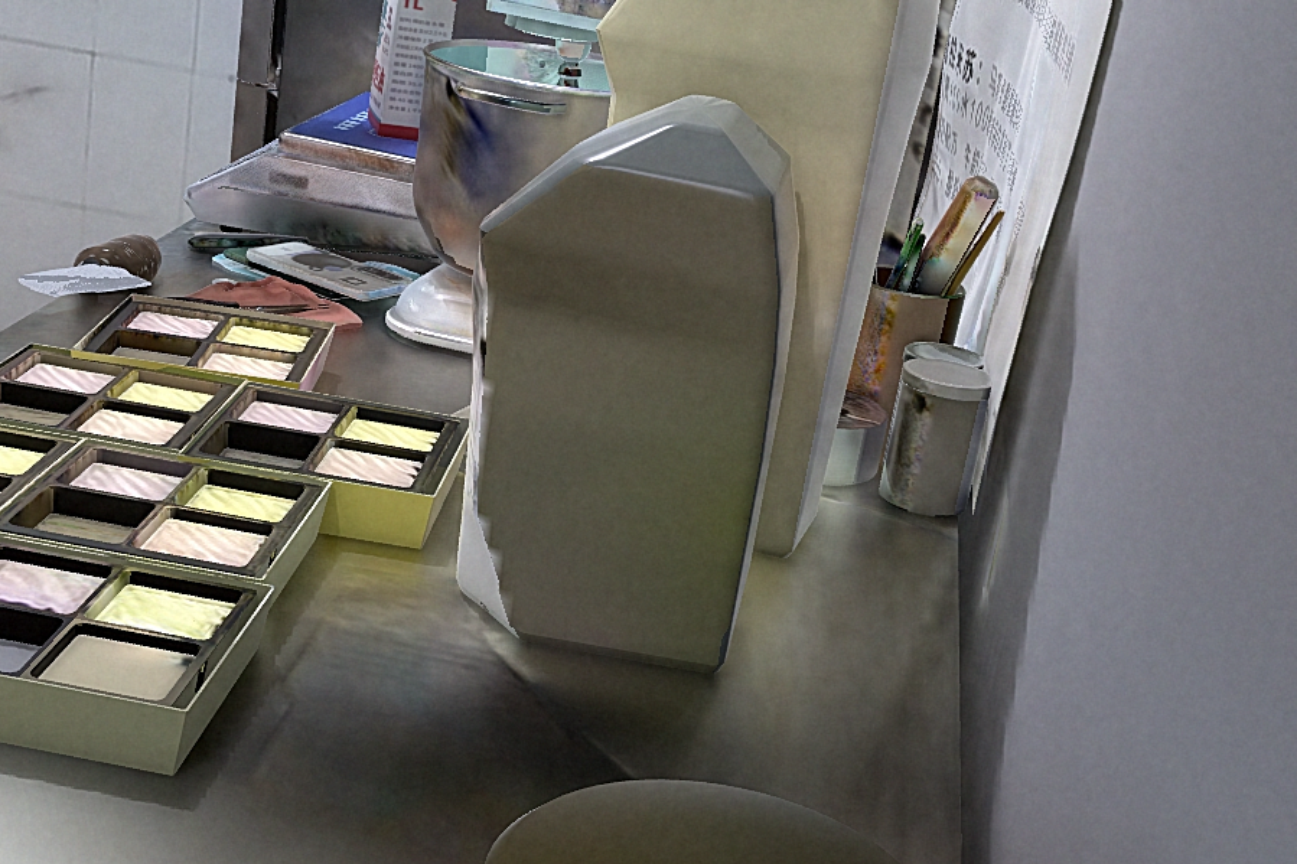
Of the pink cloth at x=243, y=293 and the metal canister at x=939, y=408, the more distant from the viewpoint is the pink cloth.
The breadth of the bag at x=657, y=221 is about 0.20 meters.
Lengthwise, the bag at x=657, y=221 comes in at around 0.34 meters.
